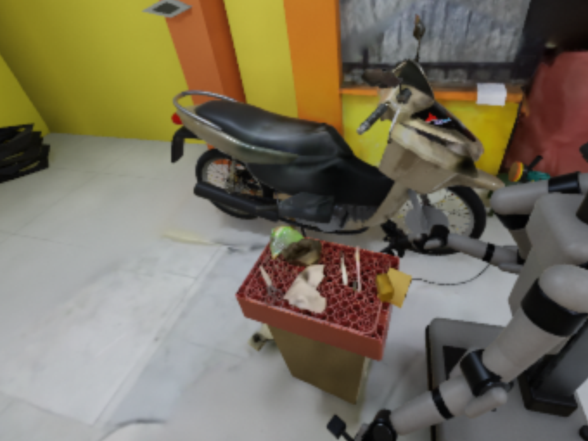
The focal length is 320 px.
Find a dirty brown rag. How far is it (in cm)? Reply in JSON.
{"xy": [310, 256], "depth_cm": 104.7}
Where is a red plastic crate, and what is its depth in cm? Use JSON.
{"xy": [355, 313], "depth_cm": 91.9}
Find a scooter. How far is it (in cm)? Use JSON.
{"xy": [274, 163], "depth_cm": 162.9}
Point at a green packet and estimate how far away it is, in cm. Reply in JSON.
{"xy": [294, 236], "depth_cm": 115.0}
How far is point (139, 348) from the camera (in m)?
1.56
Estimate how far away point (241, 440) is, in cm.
122.7
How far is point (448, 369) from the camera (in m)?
1.17
